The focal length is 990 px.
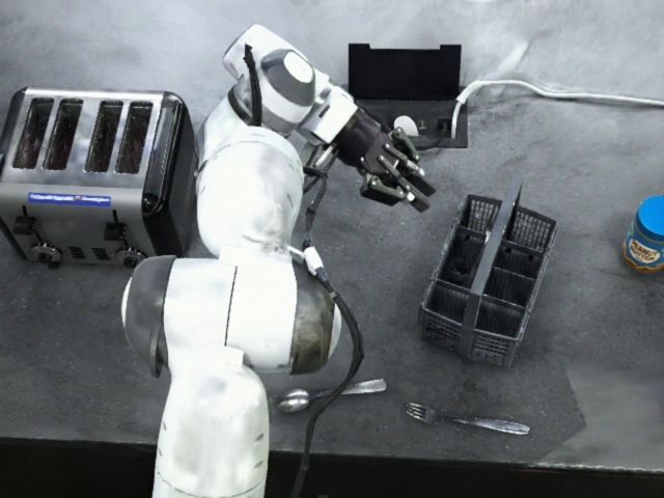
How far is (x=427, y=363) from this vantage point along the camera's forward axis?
153.3 cm

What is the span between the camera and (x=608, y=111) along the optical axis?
175.8cm

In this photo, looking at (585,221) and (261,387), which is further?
(585,221)

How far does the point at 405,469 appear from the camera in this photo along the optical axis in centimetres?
243.1

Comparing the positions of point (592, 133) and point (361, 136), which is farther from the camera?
point (592, 133)

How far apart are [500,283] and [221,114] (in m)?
0.518

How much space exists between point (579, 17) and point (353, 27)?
42.7 centimetres

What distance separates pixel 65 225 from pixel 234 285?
0.649m

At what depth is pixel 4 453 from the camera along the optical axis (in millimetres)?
2491

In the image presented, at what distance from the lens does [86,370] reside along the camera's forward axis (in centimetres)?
155.0

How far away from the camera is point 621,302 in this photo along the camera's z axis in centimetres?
157.1

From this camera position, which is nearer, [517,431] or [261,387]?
[261,387]

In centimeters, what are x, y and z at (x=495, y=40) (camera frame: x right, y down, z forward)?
(30.5, -38.8, 184.9)

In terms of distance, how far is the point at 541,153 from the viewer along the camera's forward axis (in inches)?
67.70

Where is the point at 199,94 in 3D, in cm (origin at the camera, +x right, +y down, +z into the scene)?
(-24.2, -28.2, 181.3)

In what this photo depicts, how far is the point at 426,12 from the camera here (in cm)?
189.0

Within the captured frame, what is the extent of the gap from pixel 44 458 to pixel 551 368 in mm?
1469
